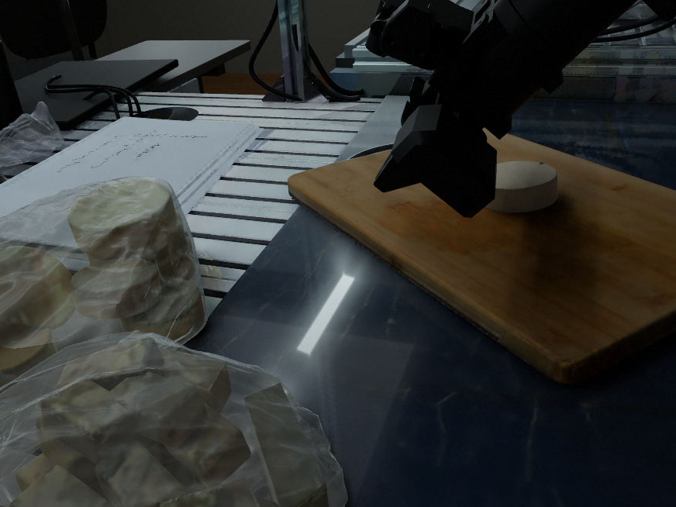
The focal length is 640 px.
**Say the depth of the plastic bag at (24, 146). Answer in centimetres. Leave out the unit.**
70.4

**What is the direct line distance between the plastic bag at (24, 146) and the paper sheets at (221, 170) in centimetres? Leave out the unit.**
23.4

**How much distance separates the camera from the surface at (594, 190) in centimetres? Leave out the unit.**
52.3

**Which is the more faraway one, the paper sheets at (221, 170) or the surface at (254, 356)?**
paper sheets at (221, 170)

